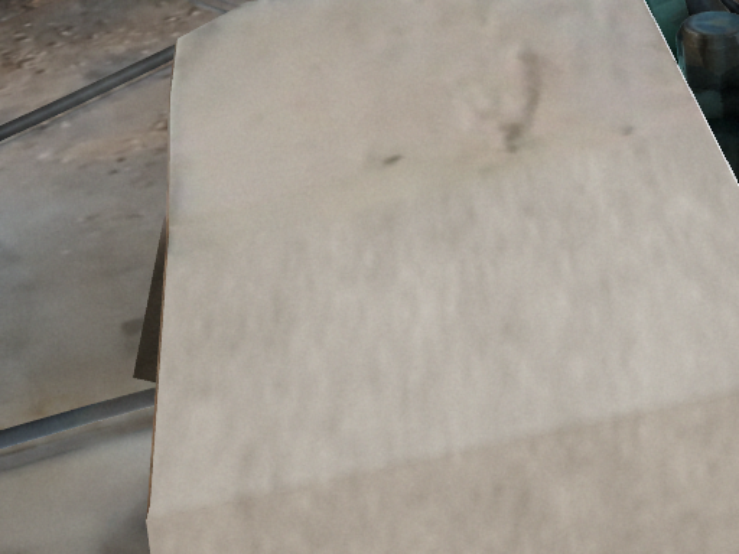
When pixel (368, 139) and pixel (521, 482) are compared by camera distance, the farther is pixel (368, 139).
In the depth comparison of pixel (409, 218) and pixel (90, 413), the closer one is pixel (409, 218).
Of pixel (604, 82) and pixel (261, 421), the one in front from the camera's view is pixel (261, 421).
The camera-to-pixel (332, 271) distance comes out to 893mm.
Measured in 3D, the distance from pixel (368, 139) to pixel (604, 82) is 111mm.
